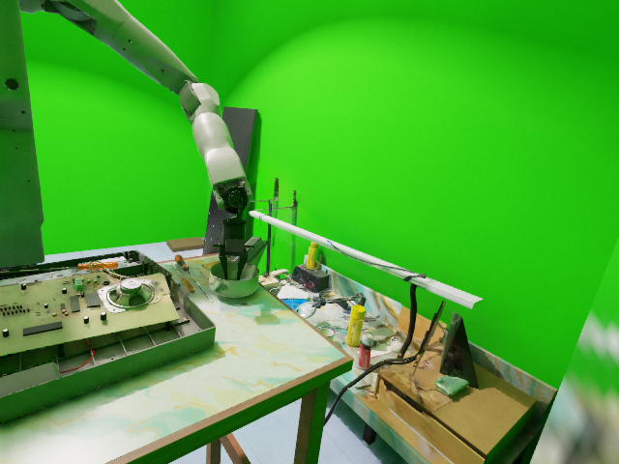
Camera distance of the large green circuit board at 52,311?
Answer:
64.1 cm
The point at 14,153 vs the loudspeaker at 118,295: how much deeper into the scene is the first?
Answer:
22.6 cm
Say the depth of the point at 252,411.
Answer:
55.9 cm
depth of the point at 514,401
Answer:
125.2 cm
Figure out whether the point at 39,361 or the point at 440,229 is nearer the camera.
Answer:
the point at 39,361
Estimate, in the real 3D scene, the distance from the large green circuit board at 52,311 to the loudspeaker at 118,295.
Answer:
10.9 cm
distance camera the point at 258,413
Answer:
56.9 cm
